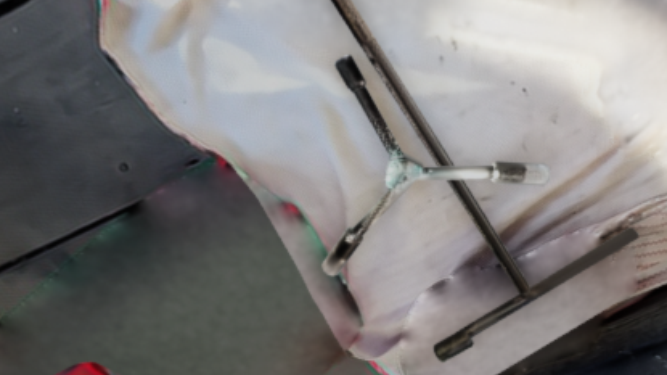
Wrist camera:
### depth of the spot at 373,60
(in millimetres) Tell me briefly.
266 millimeters.

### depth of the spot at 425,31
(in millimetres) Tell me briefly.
263 millimeters.

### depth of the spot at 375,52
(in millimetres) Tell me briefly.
263 millimeters.

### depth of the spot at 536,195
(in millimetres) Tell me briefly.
304 millimeters.

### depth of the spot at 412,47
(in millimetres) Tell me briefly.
267 millimeters.

